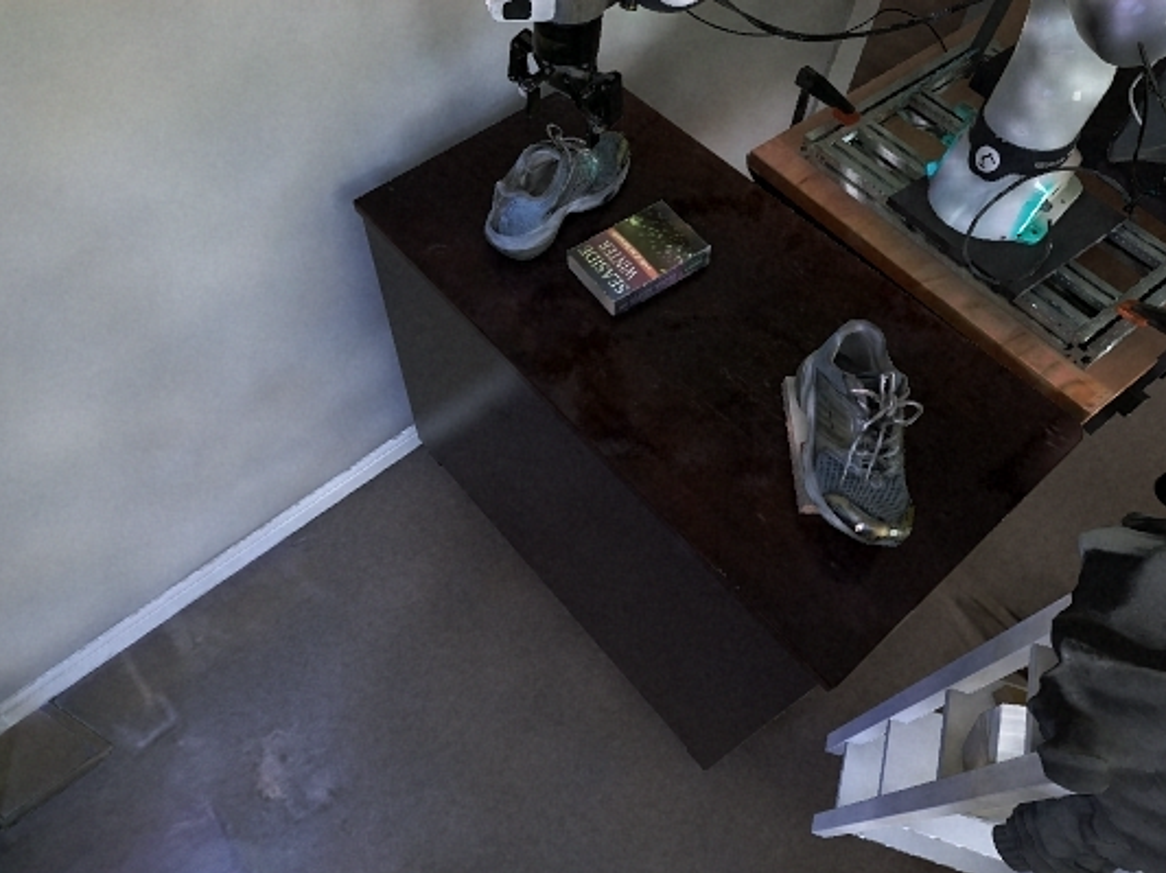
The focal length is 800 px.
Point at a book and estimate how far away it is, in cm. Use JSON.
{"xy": [655, 261], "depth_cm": 108.4}
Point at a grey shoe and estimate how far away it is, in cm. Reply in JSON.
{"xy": [530, 200], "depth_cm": 105.0}
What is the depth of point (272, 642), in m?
1.648
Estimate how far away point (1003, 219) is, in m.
1.066
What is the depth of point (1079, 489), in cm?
179.9
